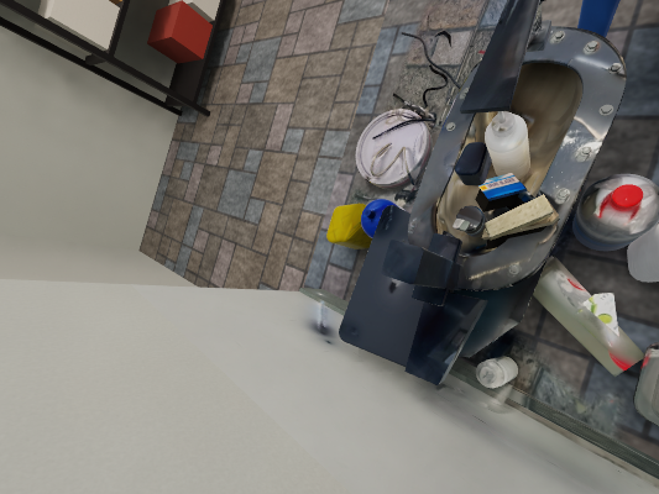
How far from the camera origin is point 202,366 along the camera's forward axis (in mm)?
455

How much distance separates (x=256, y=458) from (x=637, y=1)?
127.3 centimetres

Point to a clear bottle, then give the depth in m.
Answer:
[592,229], 0.562 m

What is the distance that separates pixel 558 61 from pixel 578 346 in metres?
0.63

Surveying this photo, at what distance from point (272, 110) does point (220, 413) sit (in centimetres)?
145.4

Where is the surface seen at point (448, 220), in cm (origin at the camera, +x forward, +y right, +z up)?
(58.4, 23.6, 5.3)

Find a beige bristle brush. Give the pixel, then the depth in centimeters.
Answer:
[529, 213], 41.3 centimeters

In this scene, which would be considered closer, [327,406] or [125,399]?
[125,399]

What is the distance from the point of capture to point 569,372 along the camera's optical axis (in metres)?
0.69

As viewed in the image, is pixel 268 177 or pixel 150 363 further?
pixel 268 177

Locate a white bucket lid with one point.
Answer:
(417, 164)

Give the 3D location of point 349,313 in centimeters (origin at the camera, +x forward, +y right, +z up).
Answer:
(64.0, 4.4, -13.9)

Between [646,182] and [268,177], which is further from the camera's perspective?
[268,177]

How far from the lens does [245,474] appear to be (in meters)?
0.30

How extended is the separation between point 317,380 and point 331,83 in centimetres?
123.0

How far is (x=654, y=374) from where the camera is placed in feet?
1.76

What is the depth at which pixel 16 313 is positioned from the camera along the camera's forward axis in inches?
17.70

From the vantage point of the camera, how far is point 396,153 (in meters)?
1.00

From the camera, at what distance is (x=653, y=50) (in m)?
0.69

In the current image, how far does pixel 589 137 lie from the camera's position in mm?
424
